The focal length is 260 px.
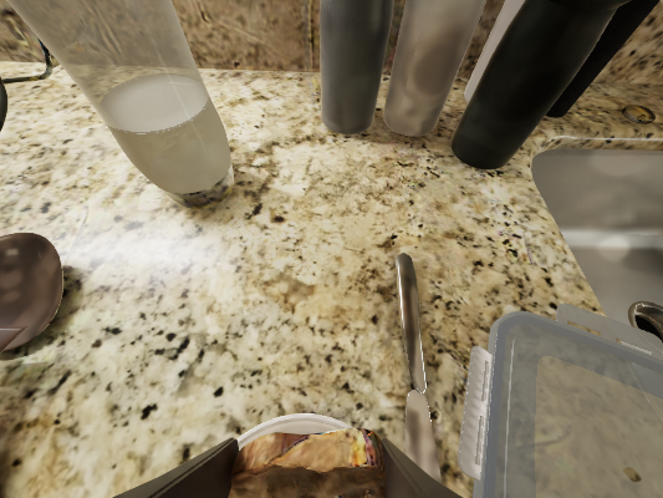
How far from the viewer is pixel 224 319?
0.211m

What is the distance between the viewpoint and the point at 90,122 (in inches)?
13.11

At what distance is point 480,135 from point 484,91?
0.133 feet

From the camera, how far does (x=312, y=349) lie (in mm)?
201

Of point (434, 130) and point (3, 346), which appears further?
point (434, 130)

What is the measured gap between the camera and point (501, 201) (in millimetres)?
283

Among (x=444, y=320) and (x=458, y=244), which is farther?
(x=458, y=244)

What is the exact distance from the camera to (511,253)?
0.249m

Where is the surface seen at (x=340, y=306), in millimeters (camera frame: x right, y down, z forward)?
(8, 49, 219)

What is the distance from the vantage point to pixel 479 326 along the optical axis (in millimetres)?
213

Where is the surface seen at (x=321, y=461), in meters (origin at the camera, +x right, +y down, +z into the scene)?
(-0.003, 0.068, 0.084)

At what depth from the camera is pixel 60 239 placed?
0.245 m

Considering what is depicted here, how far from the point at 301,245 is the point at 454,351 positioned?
157 millimetres

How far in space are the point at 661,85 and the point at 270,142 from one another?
2.119 ft

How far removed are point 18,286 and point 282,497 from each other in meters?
0.270

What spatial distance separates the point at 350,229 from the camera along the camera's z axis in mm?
259

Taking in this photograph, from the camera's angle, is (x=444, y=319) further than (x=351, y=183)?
No
